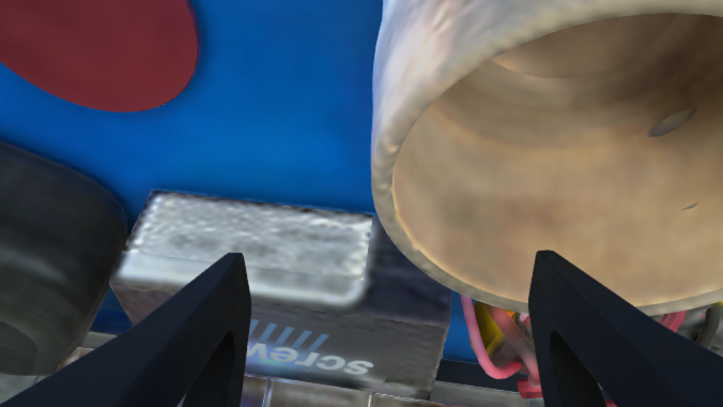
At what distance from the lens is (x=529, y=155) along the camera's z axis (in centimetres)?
19.2

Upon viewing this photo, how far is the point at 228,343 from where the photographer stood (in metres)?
0.106

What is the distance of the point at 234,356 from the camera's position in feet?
0.349

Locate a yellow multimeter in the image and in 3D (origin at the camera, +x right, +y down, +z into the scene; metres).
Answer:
(709,328), at (0.125, 0.045, 0.219)

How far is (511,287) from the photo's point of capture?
15.6cm

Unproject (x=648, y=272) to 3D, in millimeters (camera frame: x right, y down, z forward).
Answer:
(72, 17, 154)

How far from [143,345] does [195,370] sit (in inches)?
0.48

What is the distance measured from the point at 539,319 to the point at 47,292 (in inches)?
7.98

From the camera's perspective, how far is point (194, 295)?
9.2 centimetres

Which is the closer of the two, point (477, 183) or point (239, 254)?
point (239, 254)

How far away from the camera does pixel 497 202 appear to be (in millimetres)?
178

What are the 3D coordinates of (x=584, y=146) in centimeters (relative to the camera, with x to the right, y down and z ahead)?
(7.0, -1.8, 19.2)

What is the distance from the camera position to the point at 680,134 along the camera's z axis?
0.564ft

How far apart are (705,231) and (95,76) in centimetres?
20.7

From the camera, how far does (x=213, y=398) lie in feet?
0.333

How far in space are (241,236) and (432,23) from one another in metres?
0.172

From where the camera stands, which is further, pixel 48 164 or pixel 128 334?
pixel 48 164

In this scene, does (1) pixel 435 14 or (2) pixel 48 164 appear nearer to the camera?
(1) pixel 435 14
